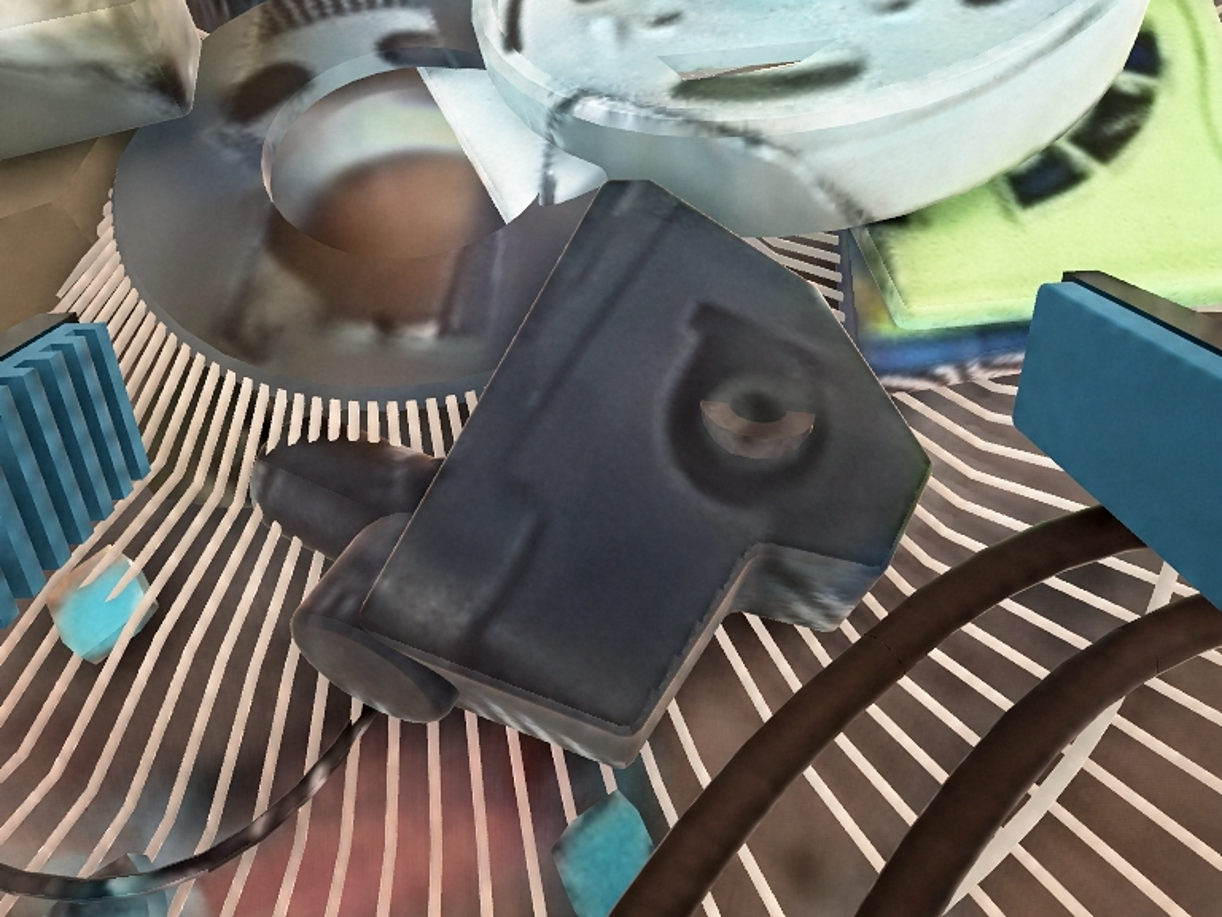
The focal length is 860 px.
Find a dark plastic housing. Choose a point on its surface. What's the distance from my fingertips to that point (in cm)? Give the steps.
Where the fingertips would meet: at (582, 374), depth ~ 8.8 cm
Dark plastic housing: at (591, 454), depth ~ 10.4 cm
Forward = object depth - fingertip depth = 10.4 - 8.8 = 1.6 cm
Right of the fingertips ~ 0.1 cm
Down from the fingertips ~ 0.8 cm
Total distance = sqrt(forward**2 + right**2 + down**2) = sqrt(1.6**2 + 0.1**2 + 0.8**2) = 1.8 cm
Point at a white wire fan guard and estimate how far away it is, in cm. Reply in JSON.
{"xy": [196, 196], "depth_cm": 13.0}
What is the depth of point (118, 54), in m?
0.116
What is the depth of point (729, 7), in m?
0.135
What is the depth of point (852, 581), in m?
0.101
